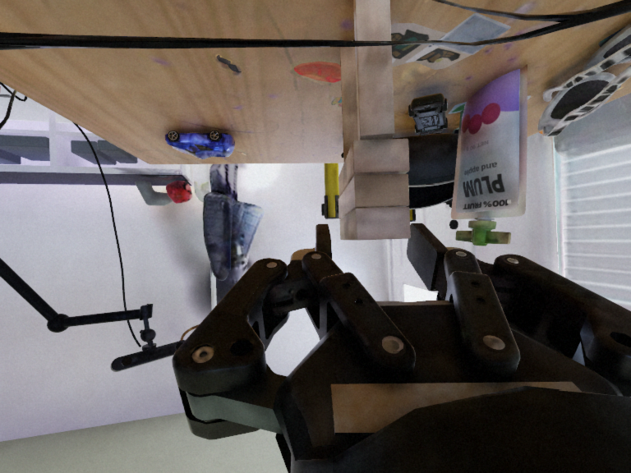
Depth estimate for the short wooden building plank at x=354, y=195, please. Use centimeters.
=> about 13 centimeters
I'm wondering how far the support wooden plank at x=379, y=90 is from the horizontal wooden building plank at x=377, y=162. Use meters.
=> about 0.03 meters
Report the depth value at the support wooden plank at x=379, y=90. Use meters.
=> about 0.12 meters
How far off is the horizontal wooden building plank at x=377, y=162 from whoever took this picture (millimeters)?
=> about 128 millimeters
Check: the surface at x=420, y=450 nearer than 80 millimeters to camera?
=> yes
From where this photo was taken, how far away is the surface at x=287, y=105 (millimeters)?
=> about 260 millimeters
